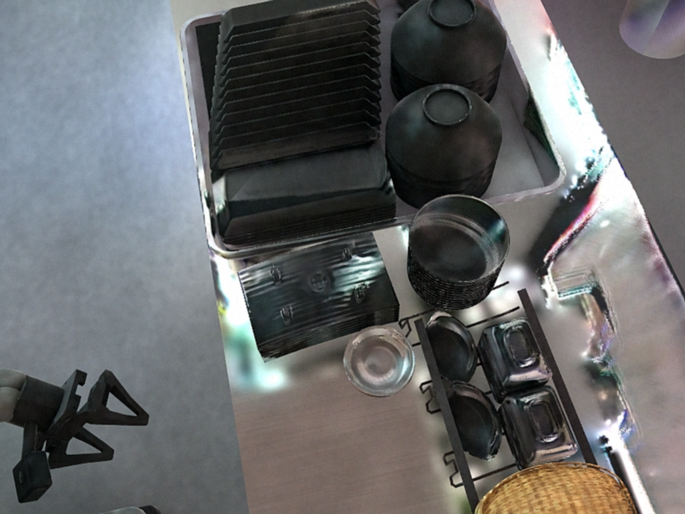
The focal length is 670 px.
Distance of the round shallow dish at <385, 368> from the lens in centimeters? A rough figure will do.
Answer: 97 centimeters
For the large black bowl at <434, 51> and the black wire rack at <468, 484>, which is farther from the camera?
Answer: the large black bowl
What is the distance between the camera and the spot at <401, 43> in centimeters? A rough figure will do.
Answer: 111 centimeters
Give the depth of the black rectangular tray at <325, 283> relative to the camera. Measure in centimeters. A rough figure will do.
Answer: 97 centimeters
